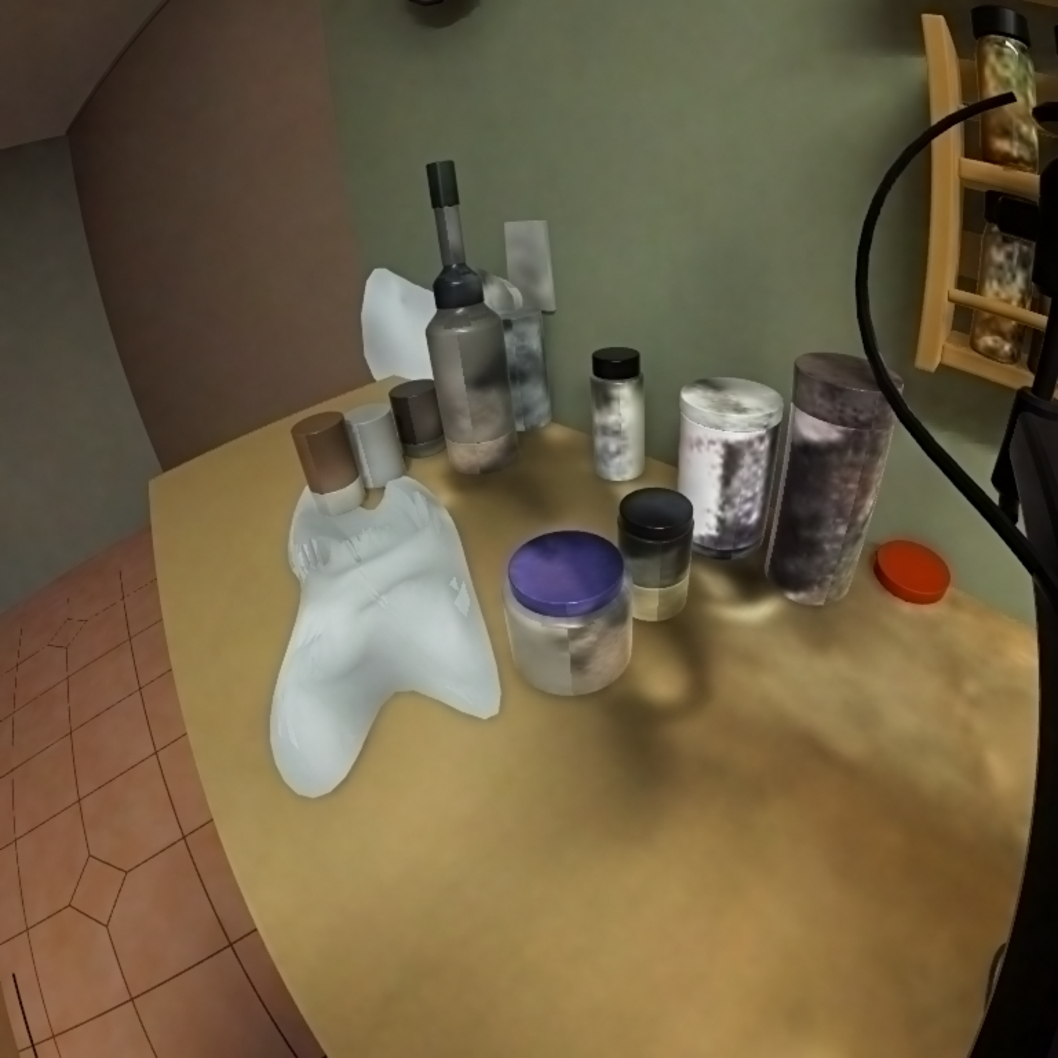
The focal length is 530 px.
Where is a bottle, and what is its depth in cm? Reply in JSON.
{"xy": [460, 346], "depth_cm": 50.5}
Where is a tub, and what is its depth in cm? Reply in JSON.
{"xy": [559, 633], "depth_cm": 29.9}
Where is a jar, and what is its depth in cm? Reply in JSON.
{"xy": [660, 546], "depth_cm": 33.8}
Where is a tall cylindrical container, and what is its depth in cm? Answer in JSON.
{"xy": [861, 423], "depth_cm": 27.8}
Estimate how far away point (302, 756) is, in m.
0.297
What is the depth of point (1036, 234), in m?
0.081
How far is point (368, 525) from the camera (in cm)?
52.6
